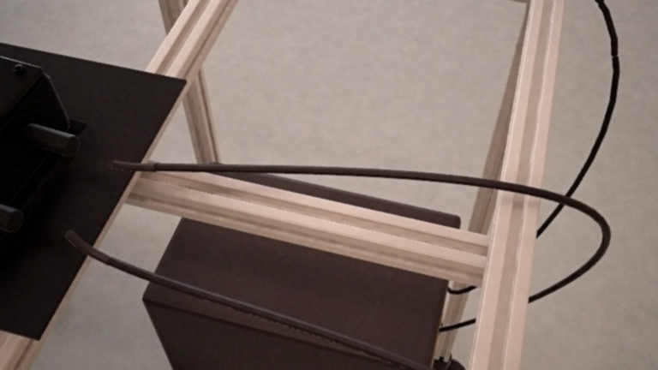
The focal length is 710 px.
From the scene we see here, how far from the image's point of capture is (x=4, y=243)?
31.9cm

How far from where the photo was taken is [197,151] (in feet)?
2.504

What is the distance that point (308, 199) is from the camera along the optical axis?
0.381m

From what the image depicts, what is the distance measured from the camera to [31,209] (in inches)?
13.00

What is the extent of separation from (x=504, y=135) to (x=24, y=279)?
17.00 inches

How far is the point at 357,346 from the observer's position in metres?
0.276

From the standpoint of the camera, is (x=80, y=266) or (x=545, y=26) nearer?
(x=80, y=266)

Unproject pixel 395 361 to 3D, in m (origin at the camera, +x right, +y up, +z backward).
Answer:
(0.025, -0.067, -0.272)

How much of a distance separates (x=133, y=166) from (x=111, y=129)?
48 millimetres

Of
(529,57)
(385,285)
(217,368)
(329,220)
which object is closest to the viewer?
(329,220)

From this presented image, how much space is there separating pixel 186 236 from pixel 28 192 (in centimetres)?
33.6

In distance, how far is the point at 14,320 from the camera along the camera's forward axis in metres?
0.309

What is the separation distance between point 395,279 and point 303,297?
0.080 meters

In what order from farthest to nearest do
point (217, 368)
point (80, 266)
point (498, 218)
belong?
1. point (217, 368)
2. point (498, 218)
3. point (80, 266)

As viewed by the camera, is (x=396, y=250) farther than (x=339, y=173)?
Yes

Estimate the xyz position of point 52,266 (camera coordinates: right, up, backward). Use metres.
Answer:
(-0.126, -0.037, -0.325)

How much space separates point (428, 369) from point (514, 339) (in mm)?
59

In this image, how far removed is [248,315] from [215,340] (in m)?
0.056

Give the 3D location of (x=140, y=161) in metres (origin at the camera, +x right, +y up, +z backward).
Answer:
(-0.096, 0.012, -0.364)

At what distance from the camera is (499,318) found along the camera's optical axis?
0.322m

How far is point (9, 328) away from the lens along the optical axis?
0.307 metres

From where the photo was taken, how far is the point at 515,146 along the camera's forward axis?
0.377 metres

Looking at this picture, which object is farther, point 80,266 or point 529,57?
point 529,57
